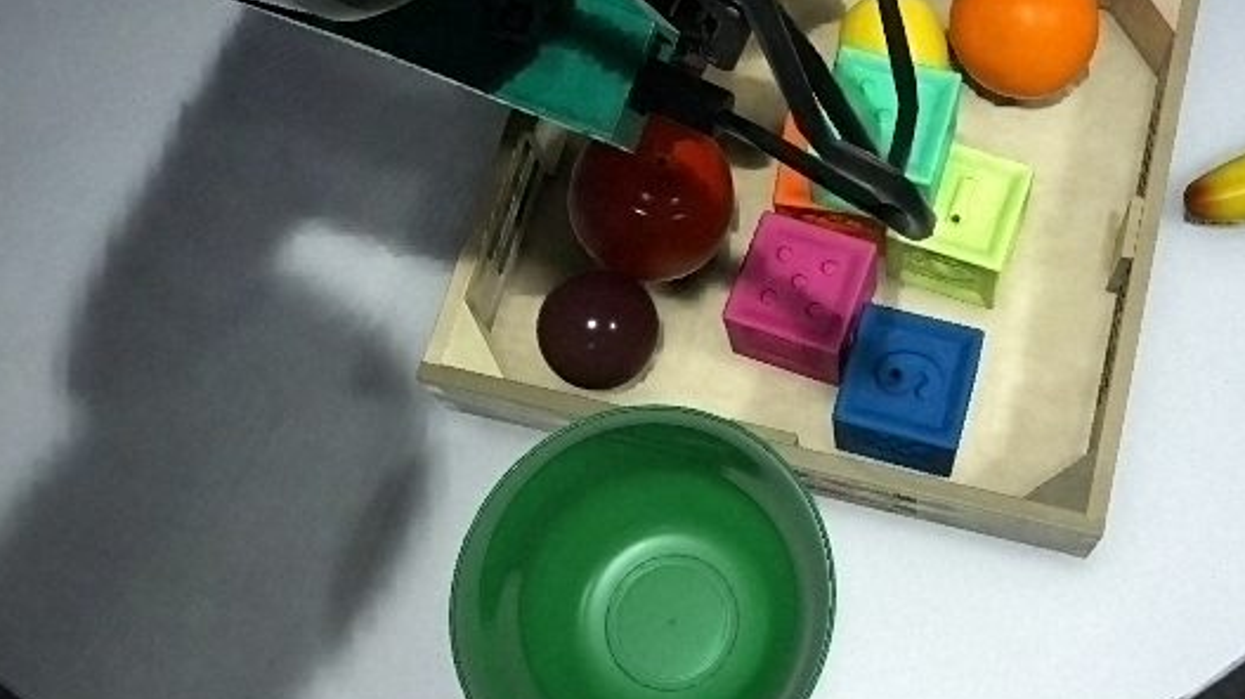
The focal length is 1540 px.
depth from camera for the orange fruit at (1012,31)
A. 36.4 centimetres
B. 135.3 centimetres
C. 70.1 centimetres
C
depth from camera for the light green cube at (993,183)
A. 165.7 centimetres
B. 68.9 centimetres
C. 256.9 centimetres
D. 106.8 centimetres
B
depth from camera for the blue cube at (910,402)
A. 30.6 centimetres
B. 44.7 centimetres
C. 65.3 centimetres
C
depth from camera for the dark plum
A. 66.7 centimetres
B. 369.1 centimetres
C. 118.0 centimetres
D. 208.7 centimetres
A
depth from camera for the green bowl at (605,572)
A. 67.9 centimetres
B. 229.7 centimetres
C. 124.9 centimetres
A
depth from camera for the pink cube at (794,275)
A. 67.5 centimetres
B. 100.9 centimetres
A
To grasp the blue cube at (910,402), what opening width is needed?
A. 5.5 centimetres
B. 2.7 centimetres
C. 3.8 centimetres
A
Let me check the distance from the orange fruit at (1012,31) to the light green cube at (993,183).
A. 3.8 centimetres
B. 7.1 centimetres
B
